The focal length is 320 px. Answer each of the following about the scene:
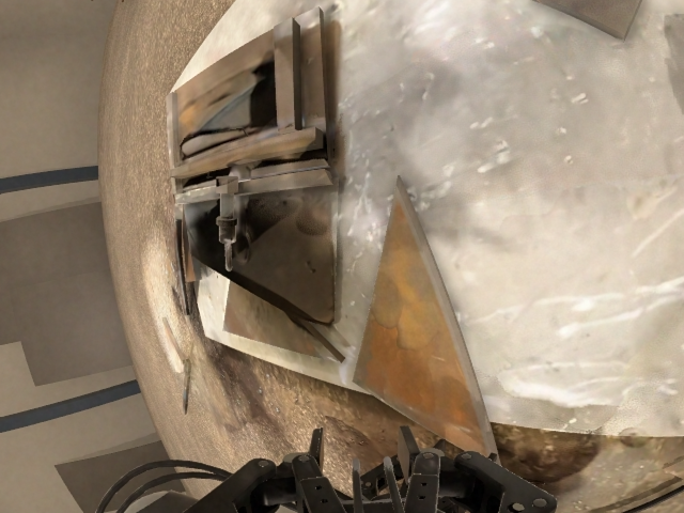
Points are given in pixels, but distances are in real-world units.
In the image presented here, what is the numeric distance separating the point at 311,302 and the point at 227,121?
26.7 centimetres

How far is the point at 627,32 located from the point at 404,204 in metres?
0.257

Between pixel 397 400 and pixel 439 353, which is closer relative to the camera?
pixel 439 353

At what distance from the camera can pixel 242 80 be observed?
0.361 meters

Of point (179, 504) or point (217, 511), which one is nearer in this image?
point (217, 511)

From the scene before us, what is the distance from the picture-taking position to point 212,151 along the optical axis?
403 mm

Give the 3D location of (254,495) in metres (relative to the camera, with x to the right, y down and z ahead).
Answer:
(-0.041, 0.112, 0.118)

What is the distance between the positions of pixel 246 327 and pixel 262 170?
0.310 m

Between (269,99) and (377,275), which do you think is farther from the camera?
(269,99)

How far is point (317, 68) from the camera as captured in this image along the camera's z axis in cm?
33.1

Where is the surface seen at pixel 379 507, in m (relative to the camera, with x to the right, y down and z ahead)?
(0.014, 0.095, 0.095)

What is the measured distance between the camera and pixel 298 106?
34.2cm

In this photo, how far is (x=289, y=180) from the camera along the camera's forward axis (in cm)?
36.3

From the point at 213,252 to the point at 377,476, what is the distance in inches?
14.54

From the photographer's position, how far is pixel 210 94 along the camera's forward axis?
37.8 centimetres

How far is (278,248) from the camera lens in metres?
0.411

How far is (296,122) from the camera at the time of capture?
0.341 meters
